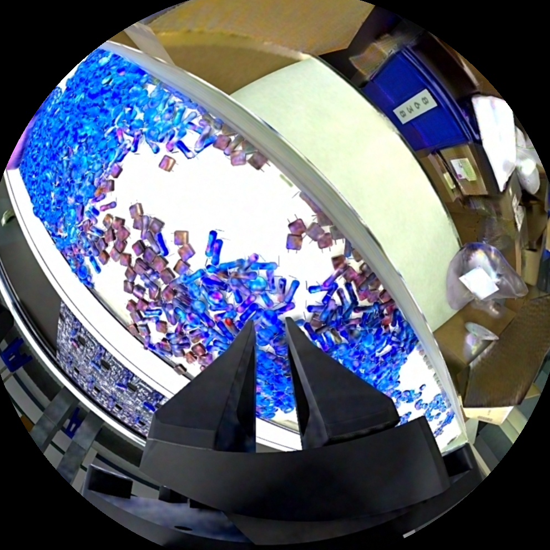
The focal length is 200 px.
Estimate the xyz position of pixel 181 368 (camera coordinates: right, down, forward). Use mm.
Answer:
(-83, 83, 151)

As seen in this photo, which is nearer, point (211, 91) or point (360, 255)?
point (211, 91)

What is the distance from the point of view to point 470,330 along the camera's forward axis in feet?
0.801

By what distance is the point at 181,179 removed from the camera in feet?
0.374

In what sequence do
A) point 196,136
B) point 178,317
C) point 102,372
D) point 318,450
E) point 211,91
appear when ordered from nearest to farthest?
point 318,450 < point 211,91 < point 196,136 < point 178,317 < point 102,372

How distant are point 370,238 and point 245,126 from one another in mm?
85

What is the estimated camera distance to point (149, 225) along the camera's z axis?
0.117m

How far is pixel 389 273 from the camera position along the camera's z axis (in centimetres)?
10.0

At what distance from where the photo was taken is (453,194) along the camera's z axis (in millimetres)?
665

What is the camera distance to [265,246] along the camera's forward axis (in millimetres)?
131

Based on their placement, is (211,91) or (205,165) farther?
(205,165)

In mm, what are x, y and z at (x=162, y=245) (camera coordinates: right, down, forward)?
(-76, -21, 121)

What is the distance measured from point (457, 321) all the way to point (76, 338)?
651 millimetres

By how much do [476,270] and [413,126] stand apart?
924 millimetres

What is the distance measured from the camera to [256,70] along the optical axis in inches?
6.32

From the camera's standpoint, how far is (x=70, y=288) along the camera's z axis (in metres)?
0.127

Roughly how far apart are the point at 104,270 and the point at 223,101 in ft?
0.507
